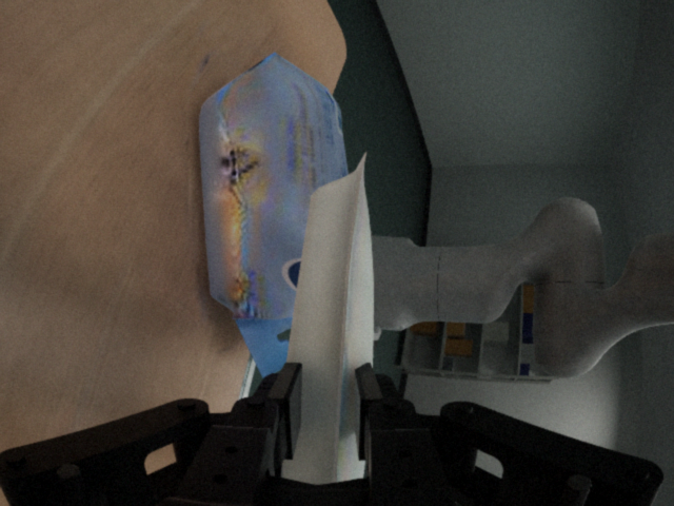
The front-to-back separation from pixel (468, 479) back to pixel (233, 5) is 7.7 inches.
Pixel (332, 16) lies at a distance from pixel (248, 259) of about 18.7 inches.
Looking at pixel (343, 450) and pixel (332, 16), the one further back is pixel (332, 16).
